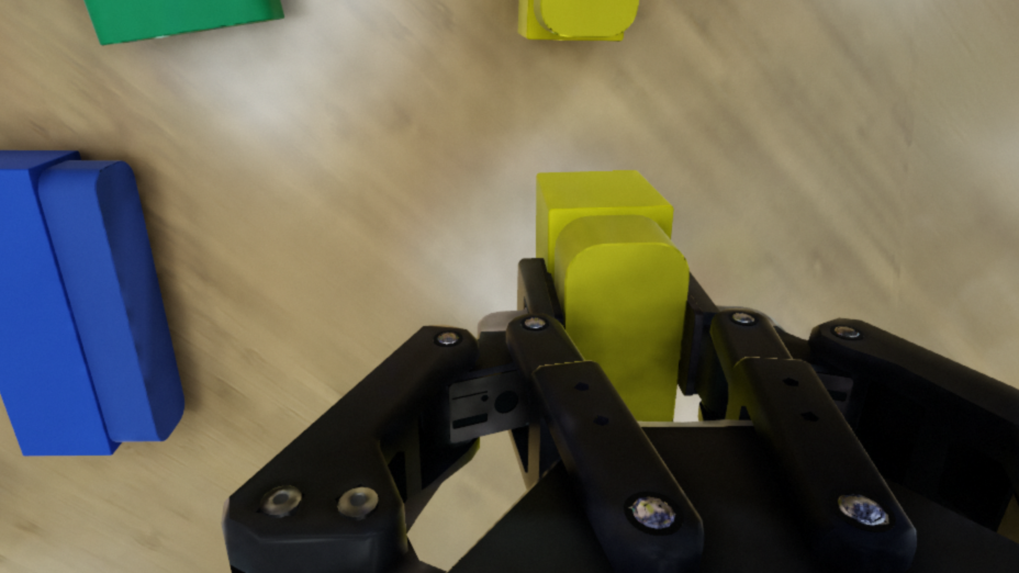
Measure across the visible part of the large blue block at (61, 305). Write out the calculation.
Physical size: about 13.0 cm
Edge pixels: (20, 150), (102, 455)
Size in the image = sqrt((102 - 20)^2 + (455 - 150)^2) = 316 px
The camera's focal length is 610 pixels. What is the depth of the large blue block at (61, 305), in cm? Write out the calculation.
Depth = focal length * physical size / size in the image = 610 * 13.0 / 316 = 25.1 cm
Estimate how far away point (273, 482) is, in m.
0.083
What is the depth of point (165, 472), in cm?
30.8
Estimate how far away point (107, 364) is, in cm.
24.8
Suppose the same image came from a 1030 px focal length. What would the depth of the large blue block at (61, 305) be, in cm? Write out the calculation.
Depth = focal length * physical size / size in the image = 1030 * 13.0 / 316 = 42.4 cm
